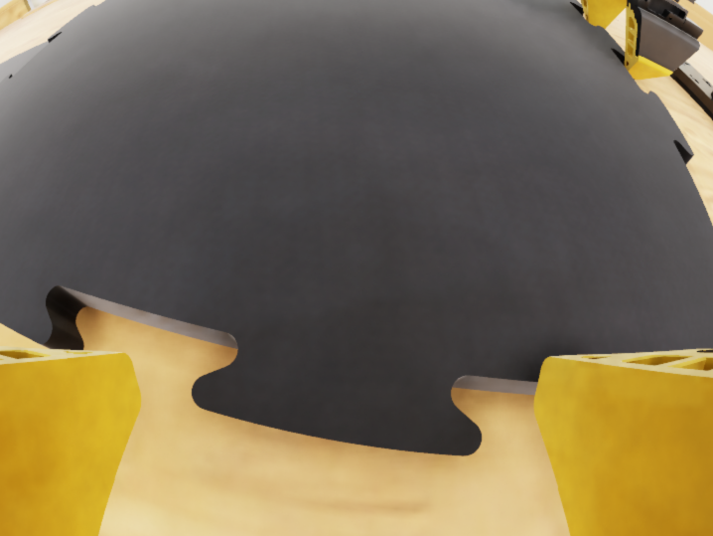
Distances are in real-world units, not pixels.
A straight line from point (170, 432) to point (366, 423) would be 6.4 centimetres long.
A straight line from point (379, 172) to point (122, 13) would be 26.3 centimetres long.
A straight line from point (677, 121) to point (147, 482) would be 38.4 centimetres long.
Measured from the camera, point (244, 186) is 10.1 centimetres away.
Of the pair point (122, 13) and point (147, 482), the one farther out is point (122, 13).
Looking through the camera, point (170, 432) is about 9.0 centimetres away.
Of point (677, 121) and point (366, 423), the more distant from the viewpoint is point (677, 121).
